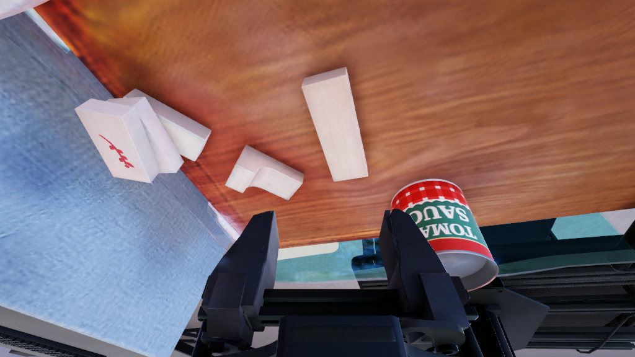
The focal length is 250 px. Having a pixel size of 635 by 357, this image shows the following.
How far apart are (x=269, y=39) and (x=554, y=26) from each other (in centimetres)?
16.9

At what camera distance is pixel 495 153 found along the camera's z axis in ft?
0.676

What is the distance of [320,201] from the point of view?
0.867 feet

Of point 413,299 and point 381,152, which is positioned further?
point 381,152

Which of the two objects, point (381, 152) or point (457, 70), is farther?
point (381, 152)

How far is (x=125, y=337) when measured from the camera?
33.3cm

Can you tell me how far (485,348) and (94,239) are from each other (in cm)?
50.2

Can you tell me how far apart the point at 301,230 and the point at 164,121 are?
18.2cm

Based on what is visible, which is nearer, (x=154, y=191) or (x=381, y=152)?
(x=381, y=152)

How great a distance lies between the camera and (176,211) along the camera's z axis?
0.411 metres

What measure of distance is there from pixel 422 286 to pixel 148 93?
224mm

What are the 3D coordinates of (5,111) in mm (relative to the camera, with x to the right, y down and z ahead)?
(-306, -65, 244)

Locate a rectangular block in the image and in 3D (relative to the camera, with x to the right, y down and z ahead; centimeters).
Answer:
(129,137), at (-12.6, -2.8, 16.7)

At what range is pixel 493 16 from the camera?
0.469ft

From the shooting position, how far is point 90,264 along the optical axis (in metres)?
0.303

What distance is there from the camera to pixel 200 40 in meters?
0.164

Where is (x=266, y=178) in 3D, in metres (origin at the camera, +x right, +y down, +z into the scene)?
(-0.047, 0.000, 0.228)

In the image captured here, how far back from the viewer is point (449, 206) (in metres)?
0.206
